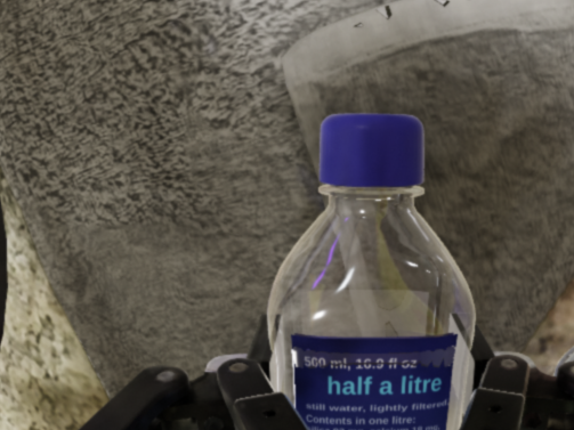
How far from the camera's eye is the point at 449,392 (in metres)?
0.132

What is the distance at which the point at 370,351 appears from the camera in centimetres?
12.9

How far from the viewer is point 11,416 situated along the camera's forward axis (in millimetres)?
243

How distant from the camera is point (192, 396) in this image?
0.125 m

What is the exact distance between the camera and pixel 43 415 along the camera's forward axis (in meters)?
0.240

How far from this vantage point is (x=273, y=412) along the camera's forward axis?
0.335 feet
